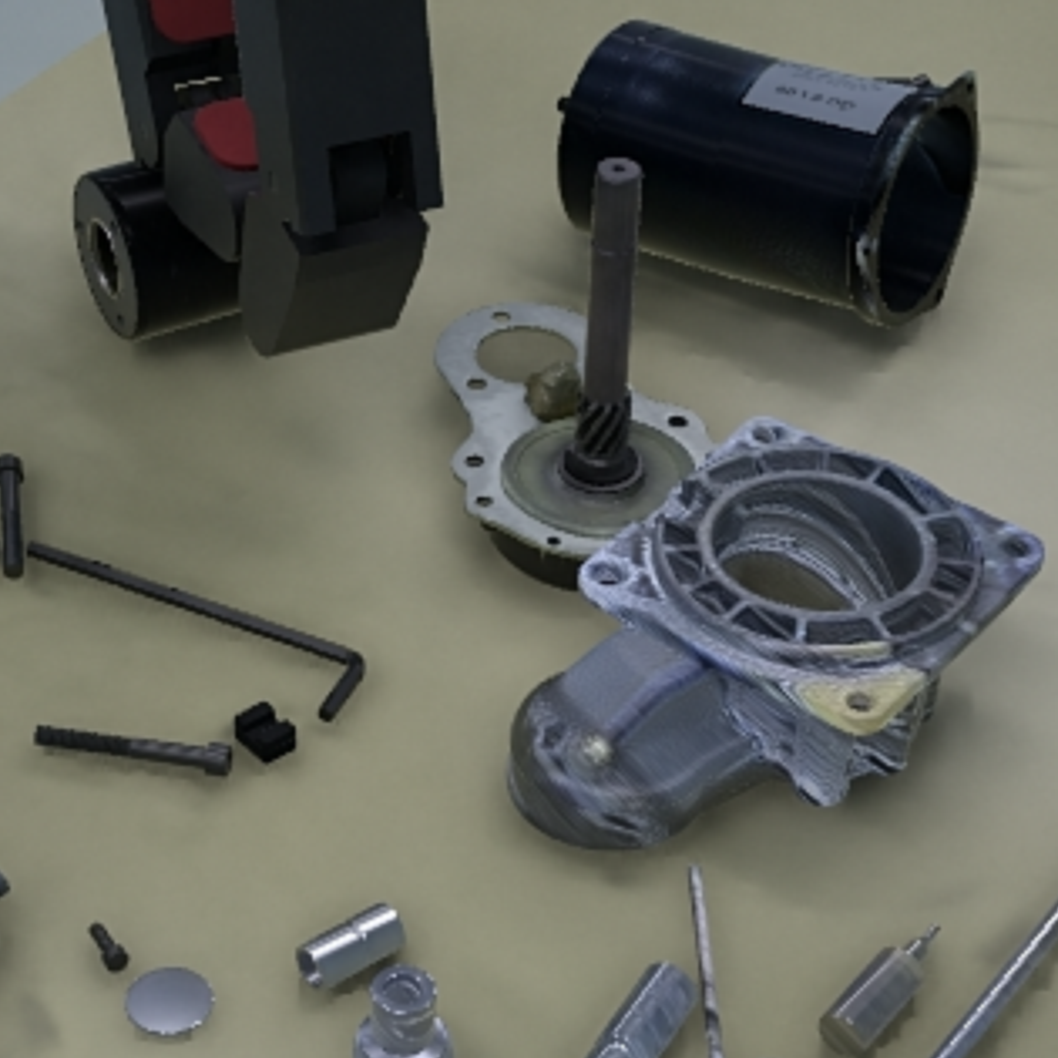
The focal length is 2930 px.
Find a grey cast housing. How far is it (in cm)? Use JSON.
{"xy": [824, 676], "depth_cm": 70.6}
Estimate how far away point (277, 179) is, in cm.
76.4
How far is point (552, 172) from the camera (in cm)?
96.2
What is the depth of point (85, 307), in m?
0.90
